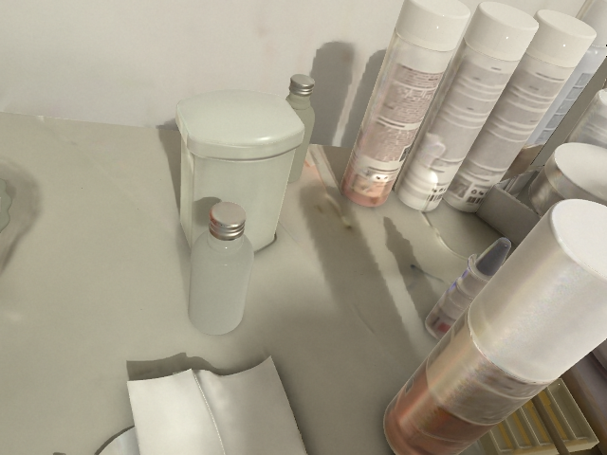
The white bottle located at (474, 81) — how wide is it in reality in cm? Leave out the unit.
4.6

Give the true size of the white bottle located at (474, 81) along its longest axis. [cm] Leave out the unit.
15.4

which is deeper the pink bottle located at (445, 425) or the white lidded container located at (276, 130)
white lidded container

